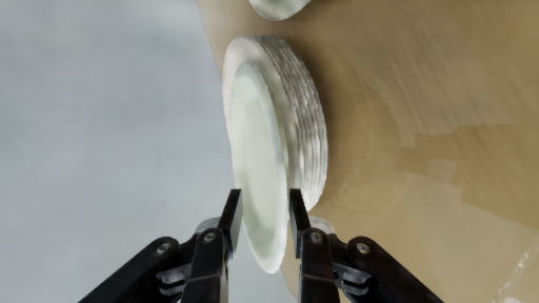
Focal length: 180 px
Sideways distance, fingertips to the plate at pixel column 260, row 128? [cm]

0.7 left

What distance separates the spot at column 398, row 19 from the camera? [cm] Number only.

9.8

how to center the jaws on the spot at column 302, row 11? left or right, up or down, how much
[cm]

3.2 right, 13.4 up

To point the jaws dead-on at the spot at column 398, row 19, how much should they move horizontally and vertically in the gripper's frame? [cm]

7.2 right, 10.9 up

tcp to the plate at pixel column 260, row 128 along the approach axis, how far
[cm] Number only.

8.6

